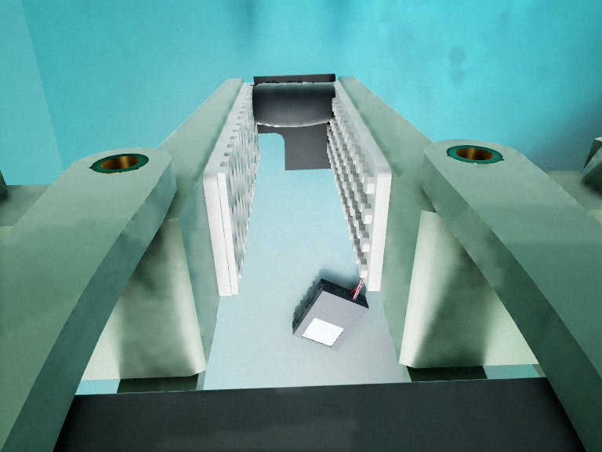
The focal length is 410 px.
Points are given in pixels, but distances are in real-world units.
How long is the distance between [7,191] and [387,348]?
198mm

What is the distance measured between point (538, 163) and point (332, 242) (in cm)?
9.0

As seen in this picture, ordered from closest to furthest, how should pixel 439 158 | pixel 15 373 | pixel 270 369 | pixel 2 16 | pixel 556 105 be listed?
pixel 15 373
pixel 439 158
pixel 2 16
pixel 556 105
pixel 270 369

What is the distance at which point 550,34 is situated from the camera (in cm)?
14.4

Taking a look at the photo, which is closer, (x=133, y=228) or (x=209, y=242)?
(x=133, y=228)

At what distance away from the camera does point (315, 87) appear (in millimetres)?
105

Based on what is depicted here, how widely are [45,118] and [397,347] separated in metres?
0.155

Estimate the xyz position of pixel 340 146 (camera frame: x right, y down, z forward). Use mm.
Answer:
(9, -18, 91)

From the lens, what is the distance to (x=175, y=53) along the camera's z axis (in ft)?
0.471

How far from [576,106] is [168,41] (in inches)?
6.00

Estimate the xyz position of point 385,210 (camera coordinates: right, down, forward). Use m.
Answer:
(0.012, -0.002, 0.060)

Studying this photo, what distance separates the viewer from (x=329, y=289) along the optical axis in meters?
0.187

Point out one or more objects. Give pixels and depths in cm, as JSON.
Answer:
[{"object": "flat grey component", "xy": [327, 314], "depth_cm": 19.1}]

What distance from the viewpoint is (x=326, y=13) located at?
0.139 metres

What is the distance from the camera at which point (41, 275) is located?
0.028 meters

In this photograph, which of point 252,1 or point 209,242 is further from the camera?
point 252,1

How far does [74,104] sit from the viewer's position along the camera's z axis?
0.151m

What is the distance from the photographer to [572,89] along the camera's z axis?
6.05 inches
